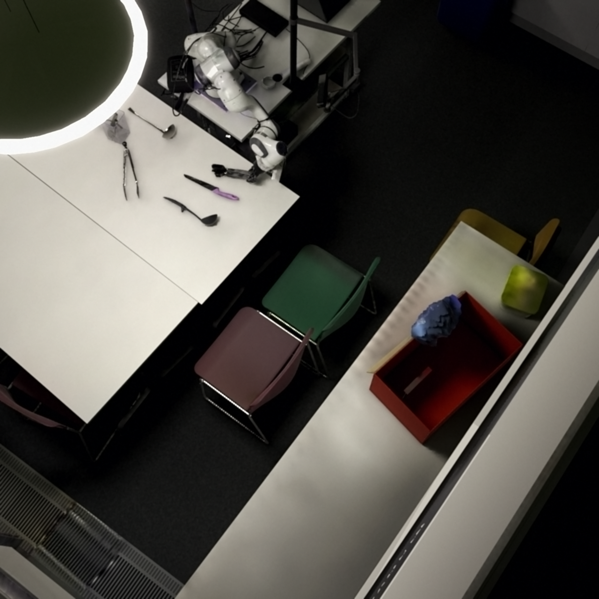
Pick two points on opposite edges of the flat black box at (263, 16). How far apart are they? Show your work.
Physical span ≈ 27.4 cm
Edge pixels: (244, 4), (283, 30)
Span in the image = sqrt((283 - 244)^2 + (30 - 4)^2) = 47 px
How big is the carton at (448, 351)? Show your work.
Physical span ≈ 53.4 cm
Edge pixels: (388, 409), (489, 313)
Span in the image = sqrt((489 - 388)^2 + (409 - 313)^2) = 139 px
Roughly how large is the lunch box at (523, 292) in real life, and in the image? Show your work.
Physical span ≈ 19.2 cm
Edge pixels: (515, 314), (532, 270)
Span in the image = sqrt((532 - 515)^2 + (314 - 270)^2) = 47 px
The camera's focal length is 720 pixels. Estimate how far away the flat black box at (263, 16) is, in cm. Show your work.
Depth = focal length * physical span / span in the image = 720 * 27.4 / 47 = 419.7 cm
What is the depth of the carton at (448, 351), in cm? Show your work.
Depth = focal length * physical span / span in the image = 720 * 53.4 / 139 = 276.6 cm
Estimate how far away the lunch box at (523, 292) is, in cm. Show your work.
Depth = focal length * physical span / span in the image = 720 * 19.2 / 47 = 294.1 cm
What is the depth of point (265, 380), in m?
3.630
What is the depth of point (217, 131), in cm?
421.2
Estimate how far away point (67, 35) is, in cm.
178.2
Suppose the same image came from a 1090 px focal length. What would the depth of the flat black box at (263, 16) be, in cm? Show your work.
Depth = focal length * physical span / span in the image = 1090 * 27.4 / 47 = 635.4 cm
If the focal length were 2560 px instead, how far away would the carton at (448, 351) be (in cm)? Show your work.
Depth = focal length * physical span / span in the image = 2560 * 53.4 / 139 = 983.5 cm
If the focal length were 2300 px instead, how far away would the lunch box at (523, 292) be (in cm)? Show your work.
Depth = focal length * physical span / span in the image = 2300 * 19.2 / 47 = 939.6 cm
